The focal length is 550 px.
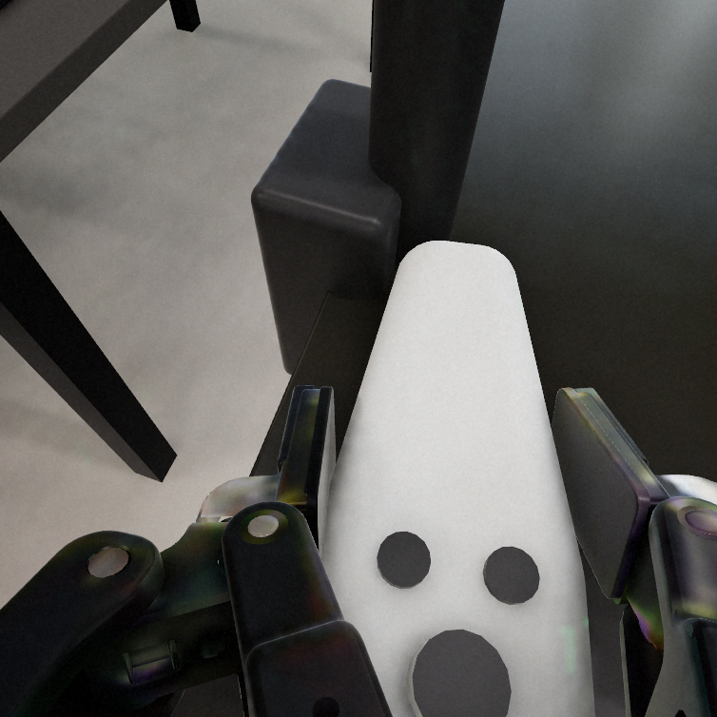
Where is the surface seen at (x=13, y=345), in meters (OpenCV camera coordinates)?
(-0.353, -0.013, 0.564)

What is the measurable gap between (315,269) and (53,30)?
0.447 metres

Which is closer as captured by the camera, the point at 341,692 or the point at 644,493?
the point at 341,692

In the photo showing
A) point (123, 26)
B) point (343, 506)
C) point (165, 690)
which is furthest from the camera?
point (123, 26)

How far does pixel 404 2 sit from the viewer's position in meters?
0.110

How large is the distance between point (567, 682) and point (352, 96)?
0.159 metres

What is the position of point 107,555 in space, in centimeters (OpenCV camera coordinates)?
(-3.2, 2.6, 7.1)

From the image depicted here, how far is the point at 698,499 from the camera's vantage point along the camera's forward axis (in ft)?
0.264

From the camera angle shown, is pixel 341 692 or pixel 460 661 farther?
pixel 460 661

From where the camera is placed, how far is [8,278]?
0.476 metres

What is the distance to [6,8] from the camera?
47.1 cm

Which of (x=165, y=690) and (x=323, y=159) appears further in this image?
(x=323, y=159)

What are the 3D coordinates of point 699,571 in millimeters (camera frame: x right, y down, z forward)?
(42, 26, 69)

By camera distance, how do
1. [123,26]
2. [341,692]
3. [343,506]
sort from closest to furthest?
[341,692], [343,506], [123,26]

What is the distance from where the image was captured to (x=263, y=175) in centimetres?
15.2

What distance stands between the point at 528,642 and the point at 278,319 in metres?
0.135

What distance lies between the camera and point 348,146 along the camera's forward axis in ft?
0.516

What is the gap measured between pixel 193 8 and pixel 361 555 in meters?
1.817

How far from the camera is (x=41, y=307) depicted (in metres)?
0.524

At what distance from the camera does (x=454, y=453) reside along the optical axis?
10.6 centimetres

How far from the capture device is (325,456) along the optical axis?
0.101m

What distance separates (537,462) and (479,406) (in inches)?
0.60
